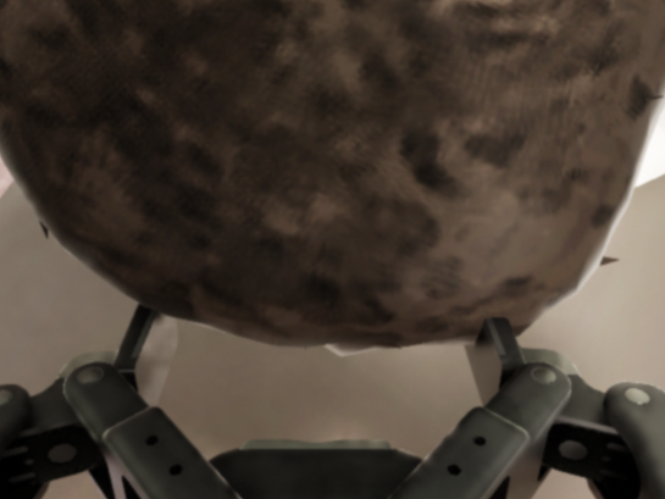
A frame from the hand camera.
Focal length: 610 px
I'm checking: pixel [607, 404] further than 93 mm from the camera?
yes
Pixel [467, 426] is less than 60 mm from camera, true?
no
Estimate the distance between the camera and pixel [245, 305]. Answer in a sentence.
By my estimate, pixel [245, 305] is 157 mm from the camera.
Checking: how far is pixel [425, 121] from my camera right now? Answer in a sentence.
Seen from the camera, pixel [425, 121] lies at a depth of 152 mm.
